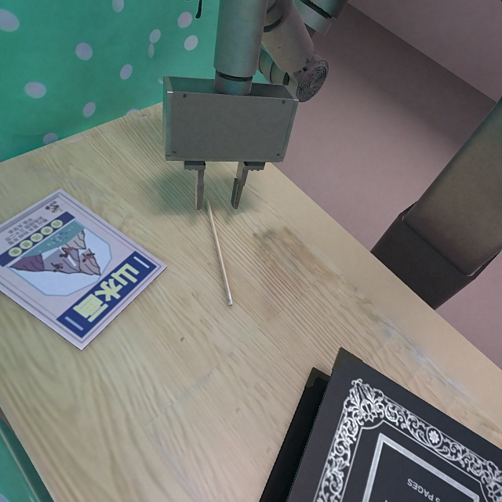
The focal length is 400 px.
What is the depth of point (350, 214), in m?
1.741
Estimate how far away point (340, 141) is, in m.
2.033
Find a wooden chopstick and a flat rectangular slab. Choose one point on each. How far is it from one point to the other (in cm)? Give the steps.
Wooden chopstick: pixel (224, 281), depth ≈ 54.3 cm
Flat rectangular slab: pixel (81, 269), depth ≈ 51.2 cm
Gap in the image plane ≈ 18.4 cm
Depth gap = 54.3 - 51.2 = 3.1 cm
Distance = √(gap in the image plane² + depth gap²) = √(18.4² + 3.1²) = 18.7 cm
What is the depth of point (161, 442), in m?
0.421
